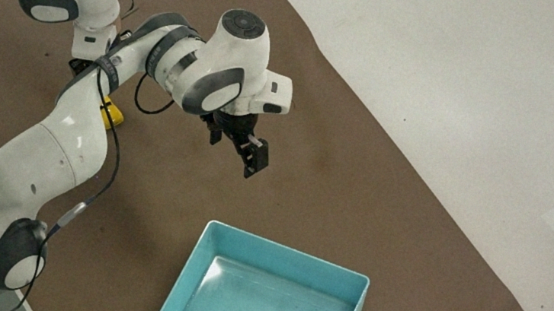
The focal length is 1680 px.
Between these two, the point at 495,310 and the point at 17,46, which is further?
the point at 17,46

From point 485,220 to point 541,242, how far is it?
0.114 metres

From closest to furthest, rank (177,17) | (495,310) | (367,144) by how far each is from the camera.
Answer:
(177,17), (495,310), (367,144)

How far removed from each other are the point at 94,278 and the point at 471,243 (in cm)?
71.5

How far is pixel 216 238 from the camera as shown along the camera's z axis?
3.122 metres

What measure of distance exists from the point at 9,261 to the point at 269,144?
95.3cm

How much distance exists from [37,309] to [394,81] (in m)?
0.867

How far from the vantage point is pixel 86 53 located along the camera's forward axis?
310.3 centimetres

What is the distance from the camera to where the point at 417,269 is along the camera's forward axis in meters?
3.146

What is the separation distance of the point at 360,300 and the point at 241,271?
266 mm

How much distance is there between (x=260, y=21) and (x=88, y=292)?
761mm

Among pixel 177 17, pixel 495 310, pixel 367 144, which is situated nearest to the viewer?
pixel 177 17

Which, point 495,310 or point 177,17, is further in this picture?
point 495,310

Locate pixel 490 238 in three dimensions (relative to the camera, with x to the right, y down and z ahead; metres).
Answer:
(0.406, 0.158, 3.189)

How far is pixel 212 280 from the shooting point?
312.5cm

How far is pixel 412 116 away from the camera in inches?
132.07

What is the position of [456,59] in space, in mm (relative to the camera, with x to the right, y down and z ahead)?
(366, -196, 3440)

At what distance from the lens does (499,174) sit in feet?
10.744

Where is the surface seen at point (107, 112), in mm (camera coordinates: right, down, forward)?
(-259, -66, 2557)

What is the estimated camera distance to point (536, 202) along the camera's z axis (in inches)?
127.45

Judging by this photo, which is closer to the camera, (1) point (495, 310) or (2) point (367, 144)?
(1) point (495, 310)

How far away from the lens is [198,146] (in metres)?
3.307

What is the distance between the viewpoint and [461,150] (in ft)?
10.849
